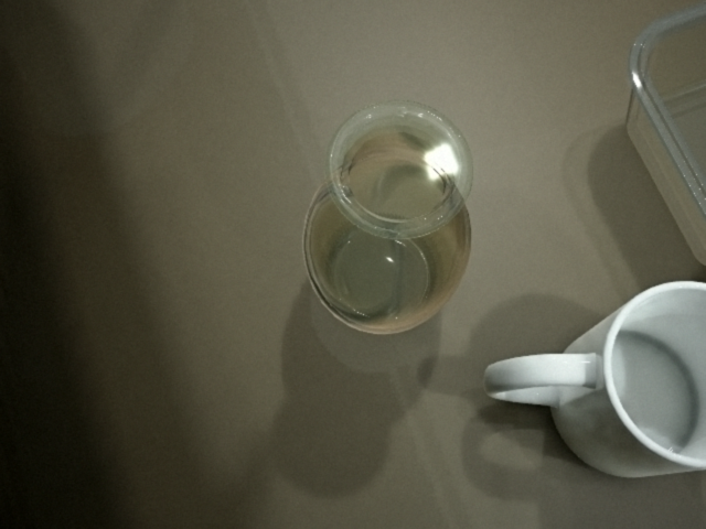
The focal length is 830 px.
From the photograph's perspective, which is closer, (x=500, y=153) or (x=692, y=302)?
(x=692, y=302)

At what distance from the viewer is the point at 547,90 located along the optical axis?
0.51m

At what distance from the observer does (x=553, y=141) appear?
497 mm

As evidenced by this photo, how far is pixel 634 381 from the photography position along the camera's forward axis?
44.8cm

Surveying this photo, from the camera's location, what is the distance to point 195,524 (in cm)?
43.1

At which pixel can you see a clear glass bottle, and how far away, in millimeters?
[377,164], 409 millimeters

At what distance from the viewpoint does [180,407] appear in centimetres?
44.8

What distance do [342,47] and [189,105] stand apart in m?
0.10

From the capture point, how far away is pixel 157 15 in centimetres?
51.7

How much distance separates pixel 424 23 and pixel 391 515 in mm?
297

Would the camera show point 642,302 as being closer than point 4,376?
Yes

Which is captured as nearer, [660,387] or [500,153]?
[660,387]

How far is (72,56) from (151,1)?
0.06 meters

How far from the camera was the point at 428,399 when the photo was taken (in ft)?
1.48

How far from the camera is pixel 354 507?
43.4 centimetres

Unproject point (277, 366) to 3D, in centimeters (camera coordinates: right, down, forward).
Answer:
(-4.2, 5.6, 45.5)

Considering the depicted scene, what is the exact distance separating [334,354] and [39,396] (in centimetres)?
16.2

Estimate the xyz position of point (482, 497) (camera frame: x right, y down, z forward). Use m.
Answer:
(0.069, 0.123, 0.437)
